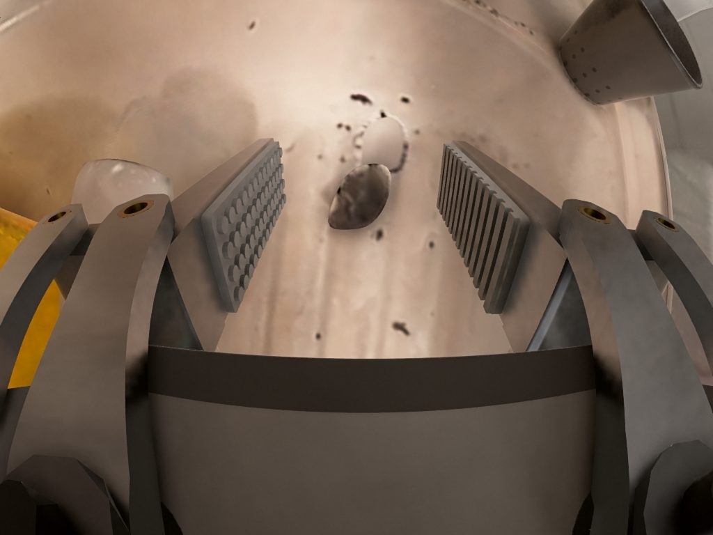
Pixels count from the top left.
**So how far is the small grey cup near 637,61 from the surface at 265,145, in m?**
0.149 meters

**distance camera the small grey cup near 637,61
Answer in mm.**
79 millimeters

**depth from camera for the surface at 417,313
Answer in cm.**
15.1 centimeters

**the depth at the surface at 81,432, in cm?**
1.3 centimeters

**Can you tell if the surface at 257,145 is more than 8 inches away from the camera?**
no

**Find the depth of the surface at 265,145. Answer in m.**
0.086 meters

